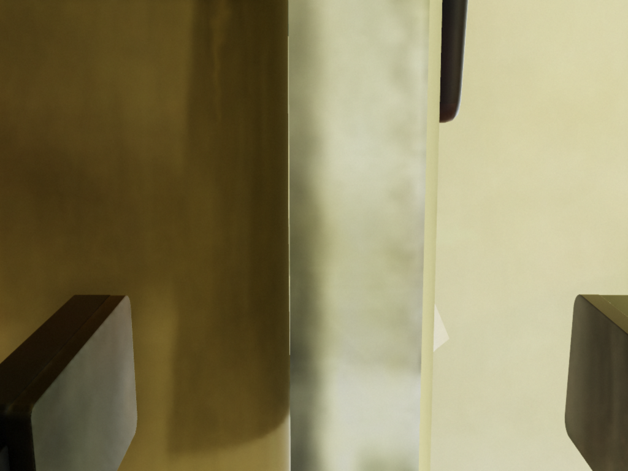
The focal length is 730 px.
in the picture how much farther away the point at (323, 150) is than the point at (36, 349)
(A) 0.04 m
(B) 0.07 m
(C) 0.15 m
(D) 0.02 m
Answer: A
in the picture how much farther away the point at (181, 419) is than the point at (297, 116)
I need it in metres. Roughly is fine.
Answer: 0.04 m
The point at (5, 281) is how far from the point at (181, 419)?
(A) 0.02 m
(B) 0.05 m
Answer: B
